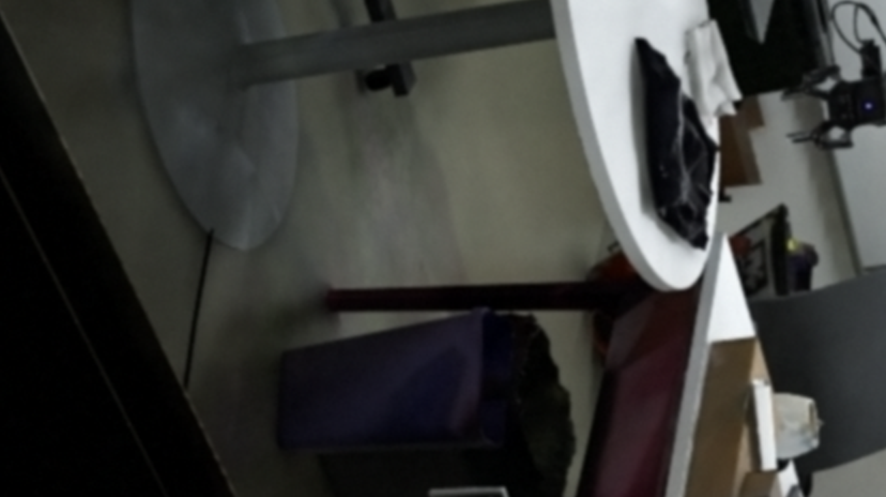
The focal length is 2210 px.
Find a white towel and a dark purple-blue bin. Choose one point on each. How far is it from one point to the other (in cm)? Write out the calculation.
White towel: at (712, 96), depth ≈ 378.8 cm
Dark purple-blue bin: at (389, 394), depth ≈ 366.4 cm
Difference in the image plane ≈ 74.0 cm
Depth difference = 378.8 − 366.4 = 12.4 cm
Total distance = √(difference in the image plane² + depth difference²) = √(74.0² + 12.4²) = 75.0 cm
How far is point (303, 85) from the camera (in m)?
4.01
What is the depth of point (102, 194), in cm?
323.1
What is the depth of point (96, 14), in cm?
328.2
